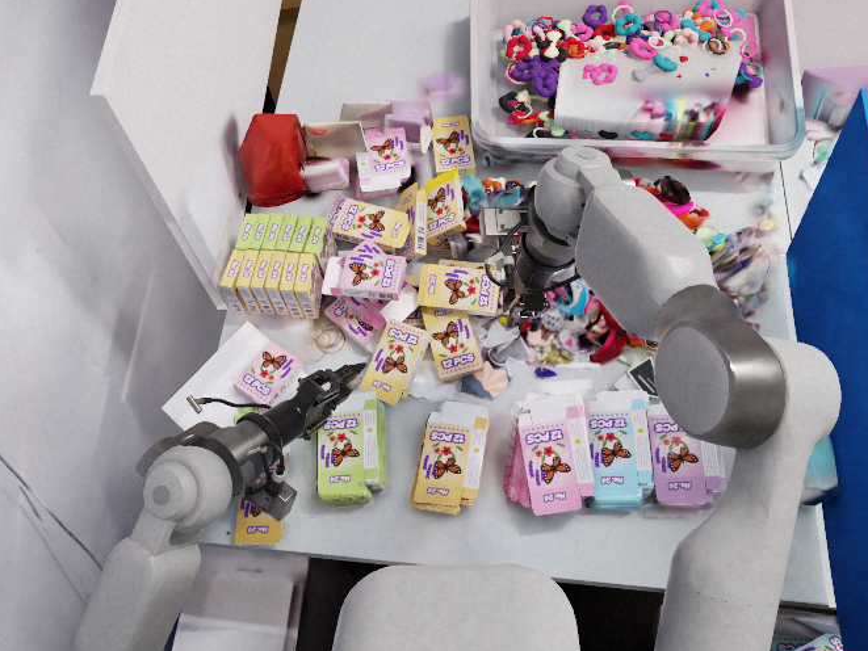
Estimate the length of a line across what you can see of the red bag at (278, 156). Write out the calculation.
Real size ≈ 11.3 cm
Endpoints: (241, 165), (306, 150)
Size in pixels = sqrt((306 - 241)^2 + (165 - 150)^2) = 67 px
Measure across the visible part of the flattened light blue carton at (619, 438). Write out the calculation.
Real size ≈ 14.9 cm
Endpoints: (616, 391), (623, 495)
Size in pixels = sqrt((623 - 616)^2 + (495 - 391)^2) = 104 px
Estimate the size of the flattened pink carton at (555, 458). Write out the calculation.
Real size ≈ 15.1 cm
Endpoints: (545, 399), (565, 511)
Size in pixels = sqrt((565 - 545)^2 + (511 - 399)^2) = 114 px
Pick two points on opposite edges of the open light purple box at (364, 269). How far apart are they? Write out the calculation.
Real size ≈ 7.1 cm
Endpoints: (362, 297), (366, 252)
Size in pixels = sqrt((366 - 362)^2 + (297 - 252)^2) = 45 px
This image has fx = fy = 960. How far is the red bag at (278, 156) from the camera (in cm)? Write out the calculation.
Distance = focal length * real size / size in pixels = 960 * 11.3 / 67 = 161.9 cm
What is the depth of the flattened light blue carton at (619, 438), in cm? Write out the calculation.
Distance = focal length * real size / size in pixels = 960 * 14.9 / 104 = 137.5 cm
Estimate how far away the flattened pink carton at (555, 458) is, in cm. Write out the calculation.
Distance = focal length * real size / size in pixels = 960 * 15.1 / 114 = 127.2 cm
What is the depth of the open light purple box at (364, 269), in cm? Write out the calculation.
Distance = focal length * real size / size in pixels = 960 * 7.1 / 45 = 151.5 cm
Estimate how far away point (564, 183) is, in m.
1.021
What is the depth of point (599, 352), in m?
1.415
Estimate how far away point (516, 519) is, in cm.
131.4
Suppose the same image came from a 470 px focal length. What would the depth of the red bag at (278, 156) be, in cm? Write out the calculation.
Distance = focal length * real size / size in pixels = 470 * 11.3 / 67 = 79.3 cm
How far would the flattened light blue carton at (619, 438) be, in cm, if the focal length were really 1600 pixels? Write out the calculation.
Distance = focal length * real size / size in pixels = 1600 * 14.9 / 104 = 229.2 cm
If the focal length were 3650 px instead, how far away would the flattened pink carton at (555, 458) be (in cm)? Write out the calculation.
Distance = focal length * real size / size in pixels = 3650 * 15.1 / 114 = 483.5 cm
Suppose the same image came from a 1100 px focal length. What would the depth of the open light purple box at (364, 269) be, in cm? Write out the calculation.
Distance = focal length * real size / size in pixels = 1100 * 7.1 / 45 = 173.6 cm
